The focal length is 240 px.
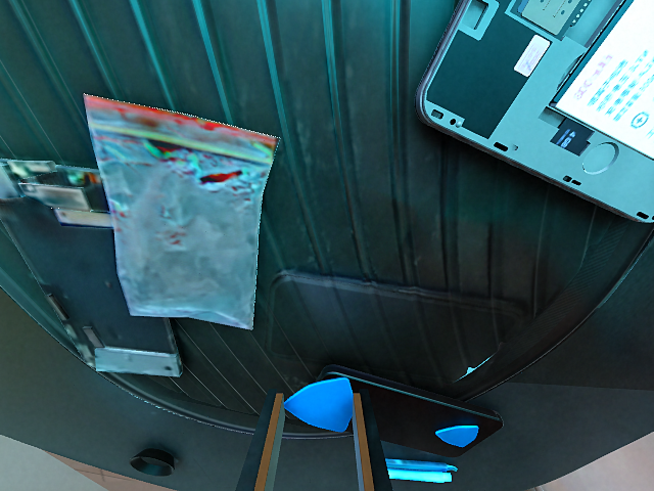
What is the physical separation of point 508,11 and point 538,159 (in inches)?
1.83

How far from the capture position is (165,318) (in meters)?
0.143

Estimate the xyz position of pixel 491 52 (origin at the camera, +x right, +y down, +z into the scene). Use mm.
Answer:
(50, -59, 73)

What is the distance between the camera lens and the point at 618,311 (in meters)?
0.130

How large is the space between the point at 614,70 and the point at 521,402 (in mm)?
201

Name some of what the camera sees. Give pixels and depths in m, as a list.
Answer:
- clear zip bag [176, 166]: 0.098 m
- silver open phone [459, 92]: 0.078 m
- blue pick [316, 405]: 0.106 m
- black phone [401, 418]: 0.175 m
- small round container [147, 461]: 0.244 m

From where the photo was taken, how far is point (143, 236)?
0.111 metres

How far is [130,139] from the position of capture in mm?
94

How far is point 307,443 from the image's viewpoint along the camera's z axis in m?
0.217

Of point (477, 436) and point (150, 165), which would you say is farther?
point (477, 436)

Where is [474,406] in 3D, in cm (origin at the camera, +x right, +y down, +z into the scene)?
(10.6, 11.5, 17.2)

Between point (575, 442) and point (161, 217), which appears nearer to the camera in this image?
point (161, 217)

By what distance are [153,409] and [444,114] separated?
28.7 centimetres

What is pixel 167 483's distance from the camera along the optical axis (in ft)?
0.913

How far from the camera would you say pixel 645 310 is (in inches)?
5.08

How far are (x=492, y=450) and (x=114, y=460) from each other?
37.6cm

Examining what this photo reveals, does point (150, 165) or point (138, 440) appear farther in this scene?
point (138, 440)

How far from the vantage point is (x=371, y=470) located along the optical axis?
77mm
